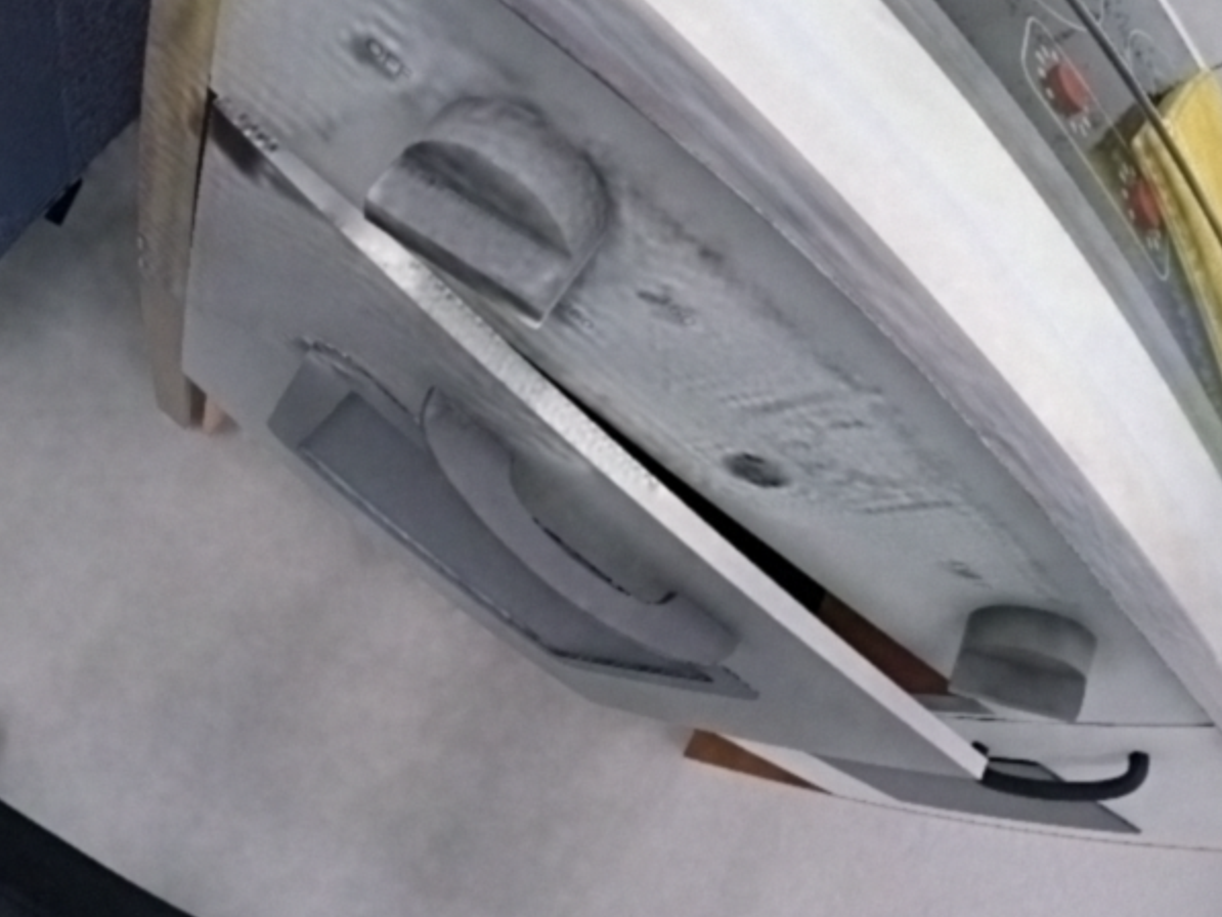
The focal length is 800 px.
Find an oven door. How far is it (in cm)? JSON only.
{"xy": [346, 416], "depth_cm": 29.2}
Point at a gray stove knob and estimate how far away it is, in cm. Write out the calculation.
Pixel: (486, 189)
Edges: (411, 141), (588, 259)
Size in the image = √((588 - 411)² + (259 - 141)²) = 213 px
Actual size ≈ 3.8 cm
Depth = focal length · actual size / size in the image = 800 · 3.8 / 213 = 14.3 cm
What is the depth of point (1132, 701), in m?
0.22
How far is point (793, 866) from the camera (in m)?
0.86
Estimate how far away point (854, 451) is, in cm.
17.1
